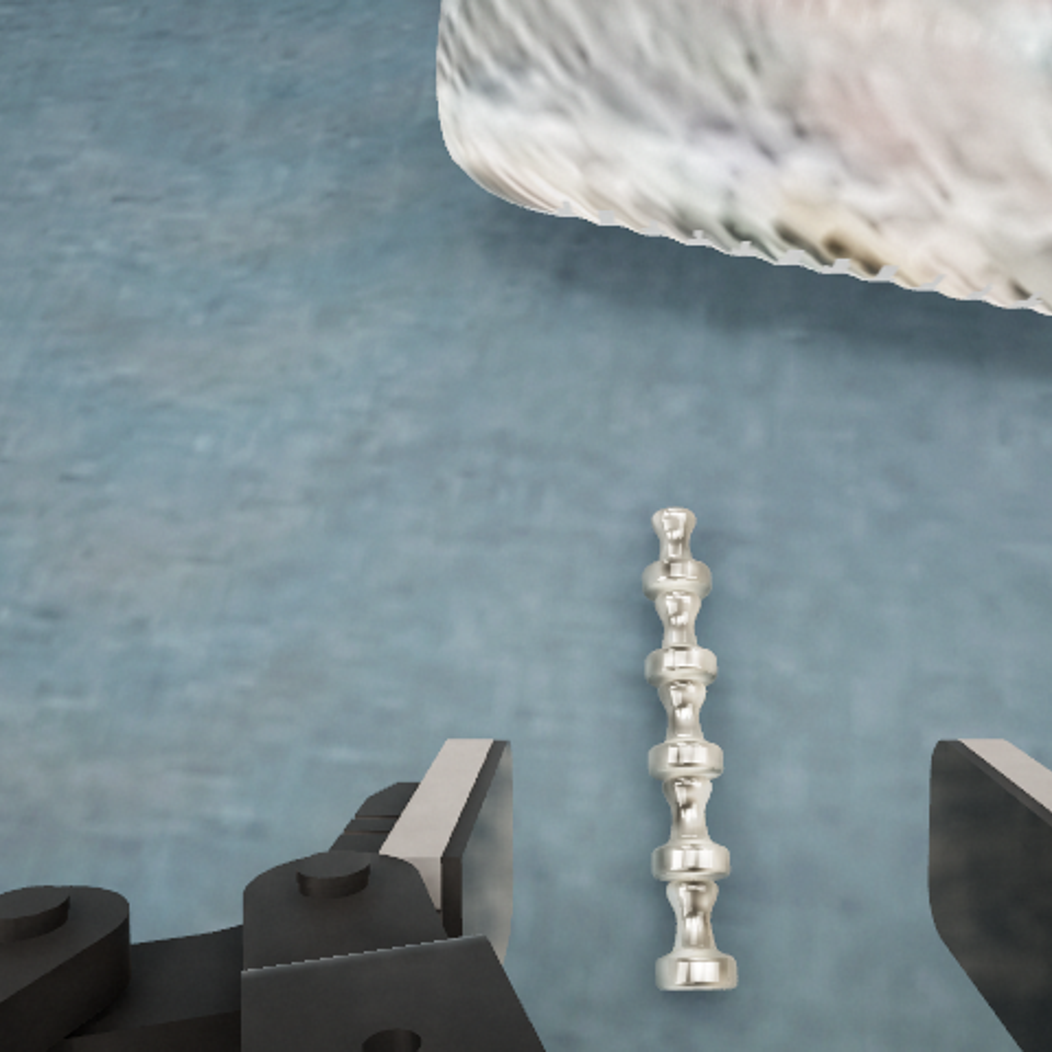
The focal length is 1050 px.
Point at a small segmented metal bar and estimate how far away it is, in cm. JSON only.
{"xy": [687, 586], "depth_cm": 18.0}
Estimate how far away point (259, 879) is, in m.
0.074
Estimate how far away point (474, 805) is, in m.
0.092
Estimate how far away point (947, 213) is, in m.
0.177
